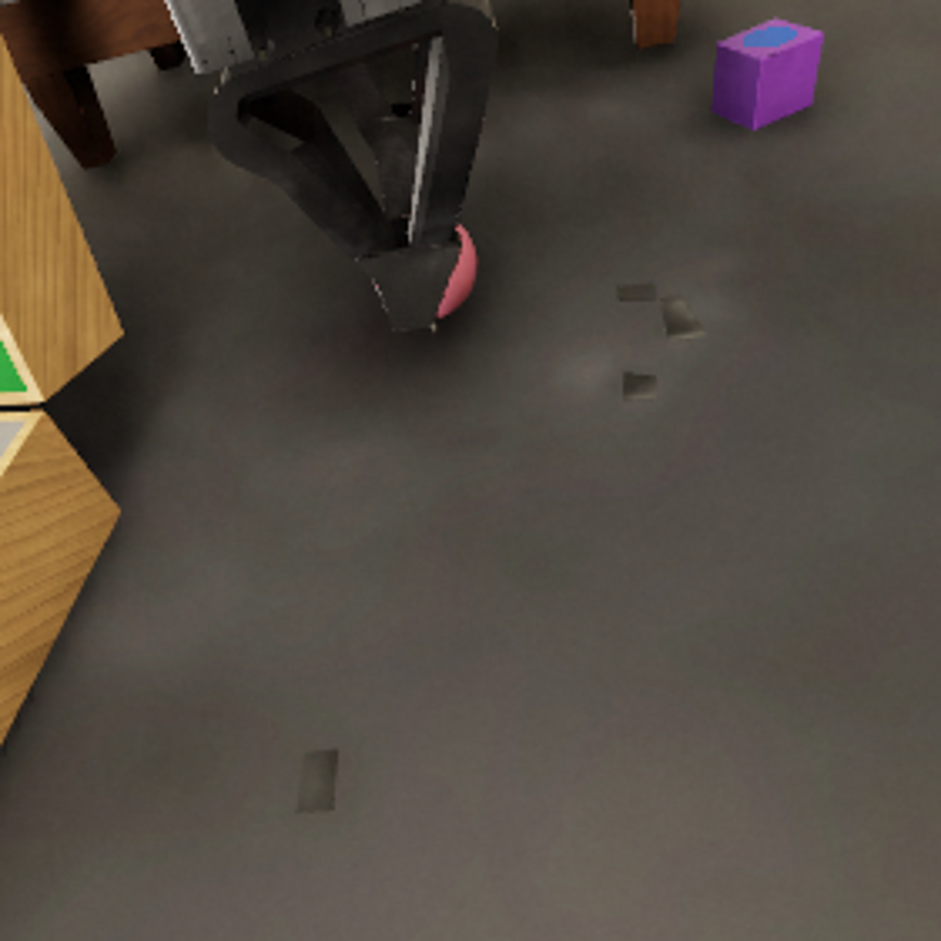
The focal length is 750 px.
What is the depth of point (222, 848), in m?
0.137
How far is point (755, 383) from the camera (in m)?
0.176
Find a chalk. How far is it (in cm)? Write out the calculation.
Location: (765, 55)
Endpoints: (755, 130), (774, 20)
Size in pixels = √((774 - 755)² + (130 - 20)²) = 112 px
Actual size ≈ 3.4 cm
Distance from the camera = focal length × actual size / size in pixels = 750 × 3.4 / 112 = 22.8 cm
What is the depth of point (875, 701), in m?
0.125
